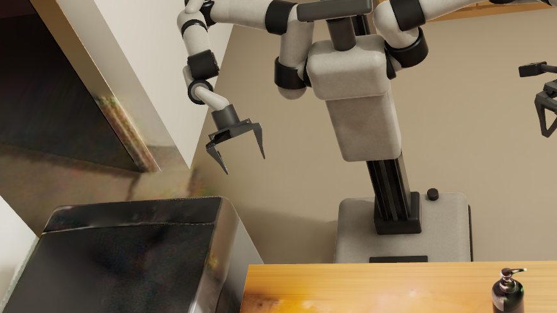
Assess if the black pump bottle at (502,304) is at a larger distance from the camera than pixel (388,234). no
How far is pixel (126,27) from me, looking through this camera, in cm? 273 cm
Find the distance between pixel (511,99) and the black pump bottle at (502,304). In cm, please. 179 cm
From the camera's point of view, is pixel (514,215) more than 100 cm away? yes
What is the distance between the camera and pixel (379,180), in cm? 224 cm
